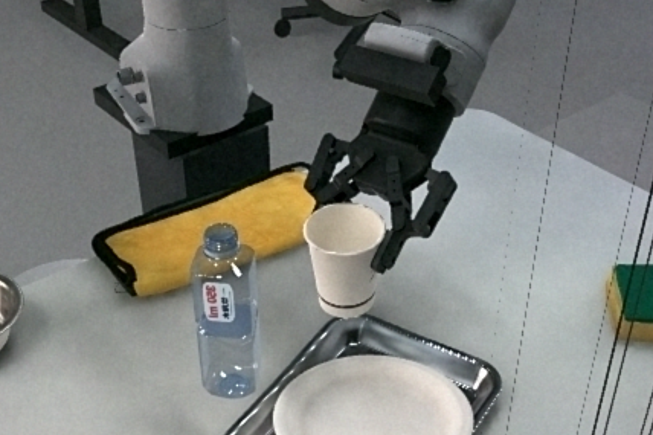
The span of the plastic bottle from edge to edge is 58mm.
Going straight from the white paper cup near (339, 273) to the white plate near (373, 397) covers 131mm.
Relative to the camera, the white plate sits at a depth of 957mm.
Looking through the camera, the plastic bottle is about 885mm away.
